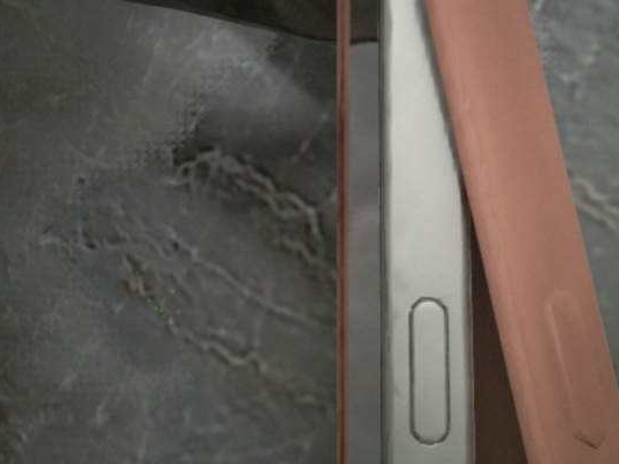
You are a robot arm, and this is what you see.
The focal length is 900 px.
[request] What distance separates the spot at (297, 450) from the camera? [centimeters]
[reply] The camera is 15.8 cm from the spot at (297, 450).
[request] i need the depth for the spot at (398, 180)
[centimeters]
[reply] Estimated at 7.3 cm.
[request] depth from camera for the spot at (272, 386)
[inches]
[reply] 6.5 in, roughly.
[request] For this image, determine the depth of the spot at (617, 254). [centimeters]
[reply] It's about 14.7 cm away.
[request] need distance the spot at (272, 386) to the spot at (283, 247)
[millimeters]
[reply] Close to 28 mm.
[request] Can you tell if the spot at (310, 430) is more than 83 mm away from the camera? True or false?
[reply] True.
